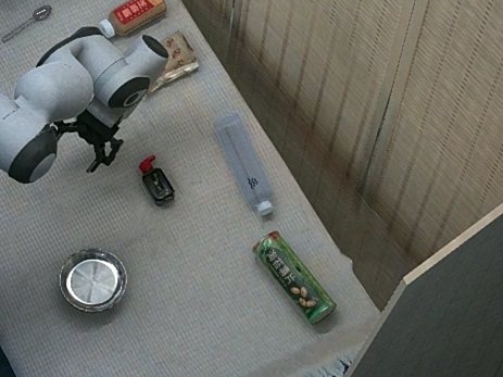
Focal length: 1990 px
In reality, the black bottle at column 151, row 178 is 5 centimetres wide.
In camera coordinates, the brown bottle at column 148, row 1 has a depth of 443 centimetres.
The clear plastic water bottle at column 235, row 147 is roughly 6 centimetres across.
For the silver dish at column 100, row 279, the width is 14 centimetres.
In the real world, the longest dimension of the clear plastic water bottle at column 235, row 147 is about 21 centimetres.
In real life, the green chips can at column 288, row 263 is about 21 centimetres long.
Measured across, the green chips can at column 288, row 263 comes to 7 centimetres.
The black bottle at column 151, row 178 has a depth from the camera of 427 centimetres.
